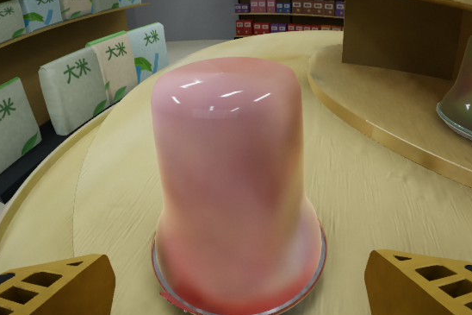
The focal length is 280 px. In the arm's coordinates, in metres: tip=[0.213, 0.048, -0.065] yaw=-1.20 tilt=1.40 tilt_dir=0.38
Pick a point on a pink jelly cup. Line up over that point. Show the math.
Pink jelly cup: pixel (245, 228)
Spot straight below the gripper: (240, 287)
Gap right in the picture ≈ 0.003 m
Gap up in the picture ≈ 0.008 m
Picture right, in the arm's axes = (cos(yaw), sin(yaw)) = (cos(-1.20), sin(-1.20)) = (0.362, -0.932)
Picture up, in the arm's axes = (-sin(yaw), cos(yaw)) = (0.932, 0.362)
Move = gap right × picture right + gap up × picture up = 0.003 × (0.362, -0.932) + 0.008 × (0.932, 0.362) = (0.009, 0.000) m
Goal = tip + move = (0.213, 0.048) + (0.009, 0.000) = (0.222, 0.048) m
Distance to move = √(0.009² + 0.000²) = 0.009 m
Already lined up (within 0.02 m)? 0.009 < 0.02, so yes
